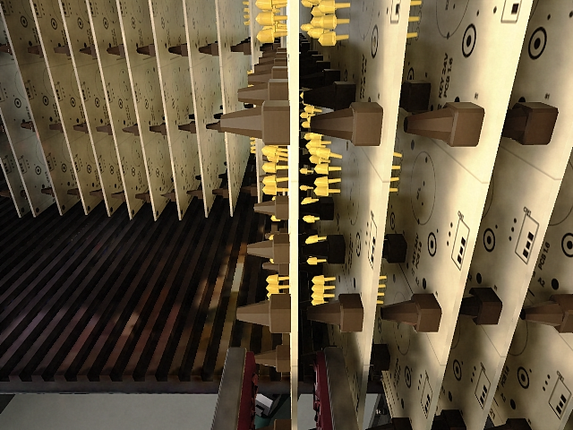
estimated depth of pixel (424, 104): 114 mm.
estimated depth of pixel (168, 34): 279 mm.
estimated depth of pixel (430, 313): 105 mm.
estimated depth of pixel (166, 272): 250 mm.
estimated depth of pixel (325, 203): 167 mm.
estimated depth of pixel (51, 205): 333 mm.
